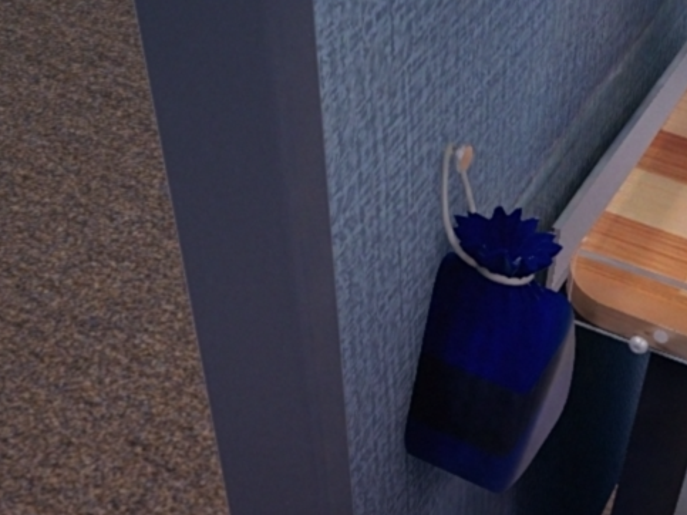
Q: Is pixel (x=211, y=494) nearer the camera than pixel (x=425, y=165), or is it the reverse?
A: Pixel (x=425, y=165), it seems.
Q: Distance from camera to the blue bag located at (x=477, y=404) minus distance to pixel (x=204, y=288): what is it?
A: The blue bag located at (x=477, y=404) sits 80 millimetres further back.
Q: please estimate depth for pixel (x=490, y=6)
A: Roughly 408 millimetres.
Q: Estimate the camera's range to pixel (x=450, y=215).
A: Looks like 430 millimetres.
